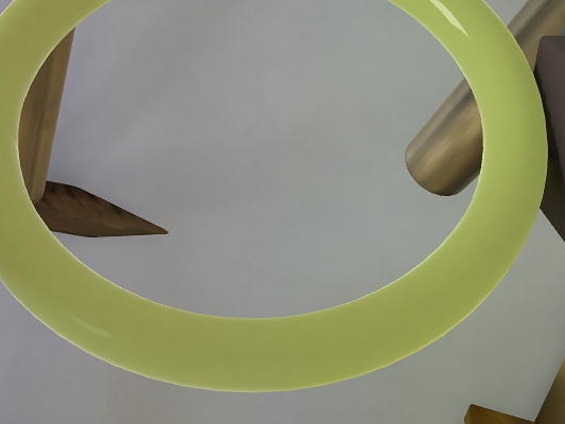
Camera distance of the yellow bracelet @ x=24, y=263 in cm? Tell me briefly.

It's 7.5 cm away.

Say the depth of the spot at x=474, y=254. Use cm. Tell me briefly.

It's about 7.7 cm away.

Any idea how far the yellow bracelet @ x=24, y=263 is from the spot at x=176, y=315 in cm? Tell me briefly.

The distance is about 1.7 cm.

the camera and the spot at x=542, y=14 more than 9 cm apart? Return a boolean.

true

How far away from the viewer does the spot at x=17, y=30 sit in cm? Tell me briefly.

Around 9.2 cm.

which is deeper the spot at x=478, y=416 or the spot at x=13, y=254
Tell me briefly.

The spot at x=478, y=416 is further away.

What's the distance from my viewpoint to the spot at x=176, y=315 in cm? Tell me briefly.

Roughly 7.3 cm from the viewpoint.

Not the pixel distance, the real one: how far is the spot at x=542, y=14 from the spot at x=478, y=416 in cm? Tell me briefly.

I get 22.4 cm.

